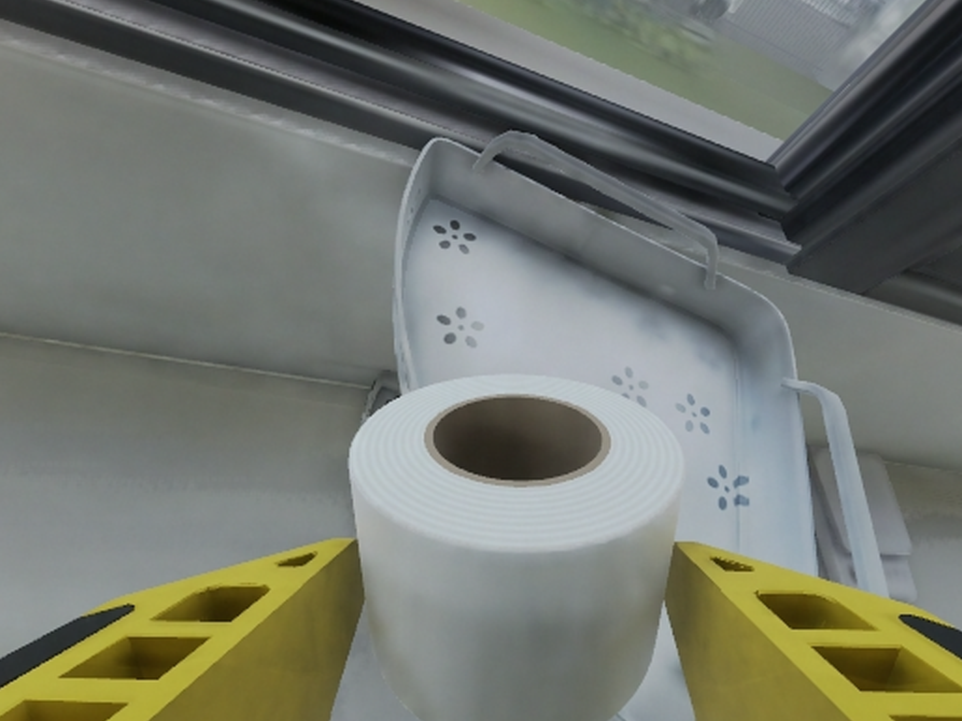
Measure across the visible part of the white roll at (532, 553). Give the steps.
Real span ≈ 5.1 cm
Endpoints: (360, 553), (672, 553)
Span in pixels = 672 - 360 = 312 px
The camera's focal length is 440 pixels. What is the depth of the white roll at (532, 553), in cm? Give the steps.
Depth = focal length × real span / span in pixels = 440 × 5.1 / 312 = 7.2 cm
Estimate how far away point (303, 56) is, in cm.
21.9
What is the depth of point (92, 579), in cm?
34.1
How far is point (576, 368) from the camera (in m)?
0.228
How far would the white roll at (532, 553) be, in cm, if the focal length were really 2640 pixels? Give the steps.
Depth = focal length × real span / span in pixels = 2640 × 5.1 / 312 = 43.2 cm
